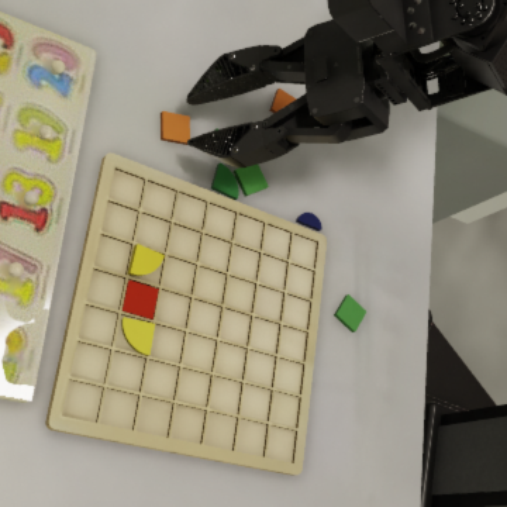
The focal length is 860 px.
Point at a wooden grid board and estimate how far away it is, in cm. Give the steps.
Pixel: (209, 387)
Edges: (172, 453), (223, 195)
Apparent size = √((223 − 172)² + (453 − 195)²) = 263 px
Actual size ≈ 23.0 cm
Distance from the camera = focal length × actual size ÷ apparent size = 860 × 23.0 ÷ 263 = 75.2 cm
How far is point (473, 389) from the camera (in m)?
1.53
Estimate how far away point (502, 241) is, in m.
2.10
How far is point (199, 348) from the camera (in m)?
0.72
